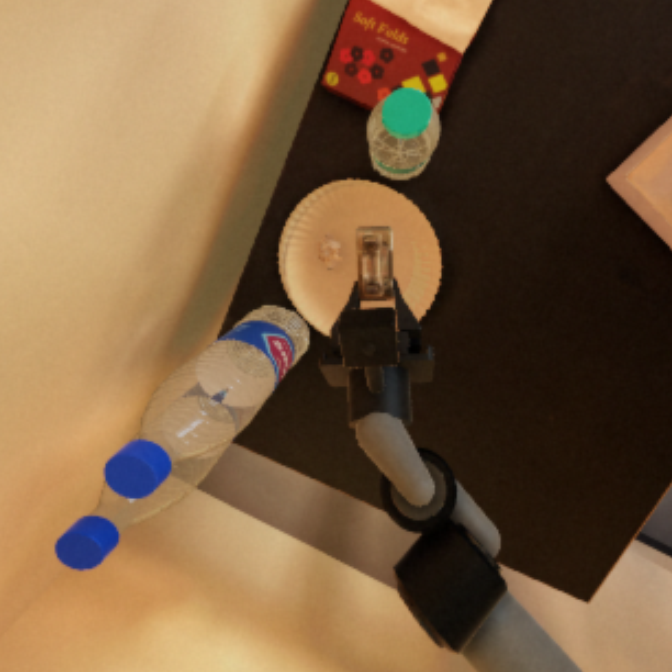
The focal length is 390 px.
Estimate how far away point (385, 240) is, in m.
0.400
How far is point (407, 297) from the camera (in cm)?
48.1
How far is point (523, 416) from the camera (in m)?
0.525
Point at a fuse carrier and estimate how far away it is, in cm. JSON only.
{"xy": [381, 273], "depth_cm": 40.7}
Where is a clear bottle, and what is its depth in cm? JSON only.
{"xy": [183, 420], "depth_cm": 27.1}
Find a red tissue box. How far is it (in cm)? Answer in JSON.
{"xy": [387, 62], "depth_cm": 43.9}
